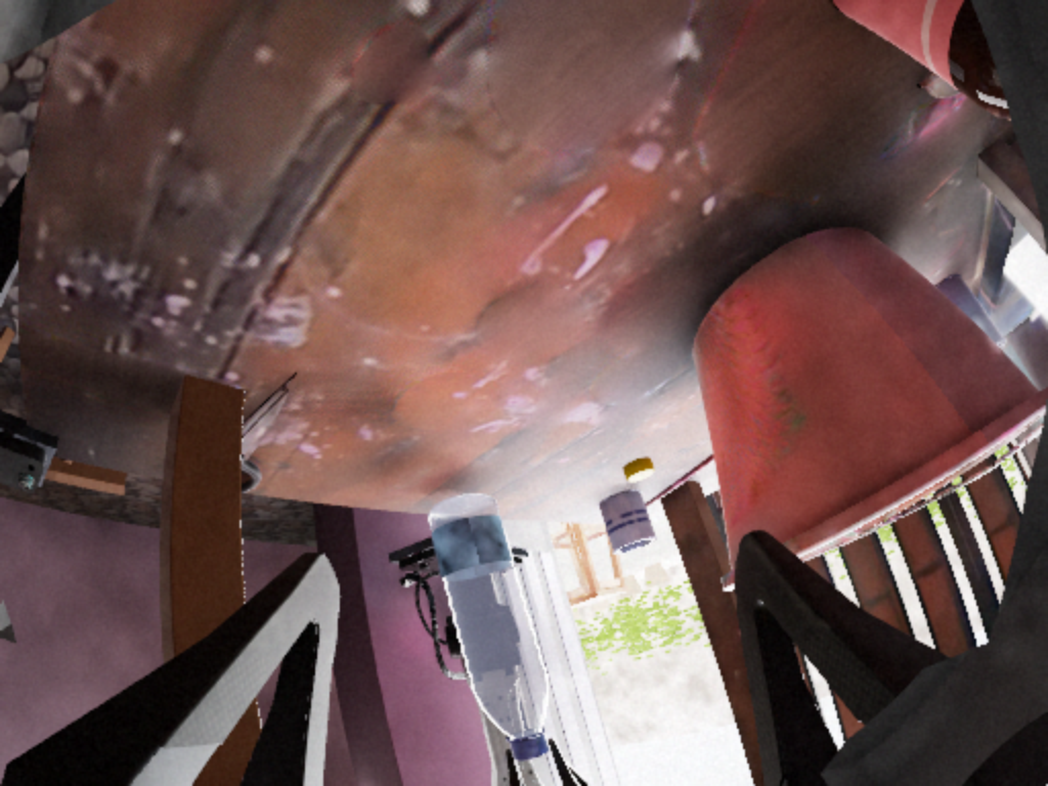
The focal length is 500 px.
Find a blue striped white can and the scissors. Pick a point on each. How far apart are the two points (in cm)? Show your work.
Blue striped white can: at (629, 522), depth ≈ 55.0 cm
Scissors: at (273, 406), depth ≈ 26.0 cm
Offset across the image ≈ 30.0 cm
Depth offset = 55.0 - 26.0 = 29.0 cm
Distance = √(offset across the image² + depth offset²) = √(30.0² + 29.0²) = 41.7 cm
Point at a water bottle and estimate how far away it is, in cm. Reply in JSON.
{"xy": [502, 643], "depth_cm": 34.1}
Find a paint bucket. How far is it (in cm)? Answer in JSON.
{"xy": [858, 394], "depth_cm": 18.8}
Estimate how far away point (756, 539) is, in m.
0.092
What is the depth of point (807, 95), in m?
0.167
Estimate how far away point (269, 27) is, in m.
0.107
